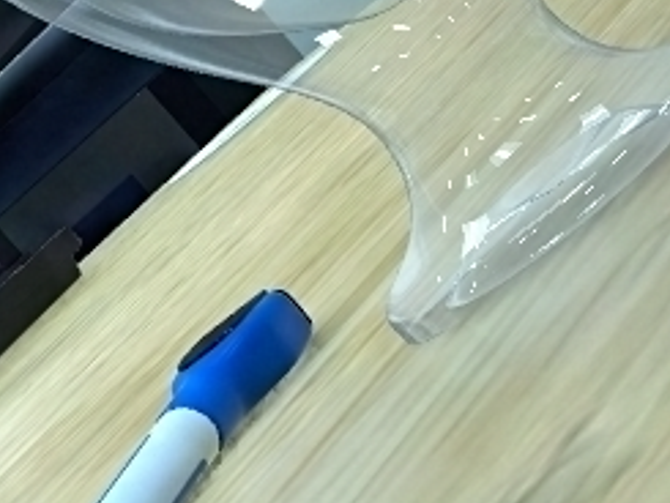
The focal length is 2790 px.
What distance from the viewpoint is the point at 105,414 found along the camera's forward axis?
0.60 meters

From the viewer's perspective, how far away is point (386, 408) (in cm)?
33.8

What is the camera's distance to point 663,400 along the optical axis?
0.783 feet

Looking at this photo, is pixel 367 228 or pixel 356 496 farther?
pixel 367 228

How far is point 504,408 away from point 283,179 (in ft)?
1.77

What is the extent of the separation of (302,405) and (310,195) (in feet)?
1.03

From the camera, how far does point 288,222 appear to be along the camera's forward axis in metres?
0.68

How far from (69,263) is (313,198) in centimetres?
47.4

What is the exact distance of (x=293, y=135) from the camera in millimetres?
957

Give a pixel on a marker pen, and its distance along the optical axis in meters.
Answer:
[154,468], 0.393 meters

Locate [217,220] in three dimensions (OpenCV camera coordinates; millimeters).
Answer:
(-37, -10, 876)

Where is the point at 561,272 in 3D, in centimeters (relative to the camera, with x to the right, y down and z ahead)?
(2.7, 0.2, 33.2)

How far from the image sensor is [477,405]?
11.72 inches

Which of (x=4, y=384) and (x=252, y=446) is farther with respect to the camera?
(x=4, y=384)

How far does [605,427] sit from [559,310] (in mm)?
67

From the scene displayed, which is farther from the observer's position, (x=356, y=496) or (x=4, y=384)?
(x=4, y=384)

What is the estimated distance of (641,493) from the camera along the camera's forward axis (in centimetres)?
21.7

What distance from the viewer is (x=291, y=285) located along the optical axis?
54.9cm
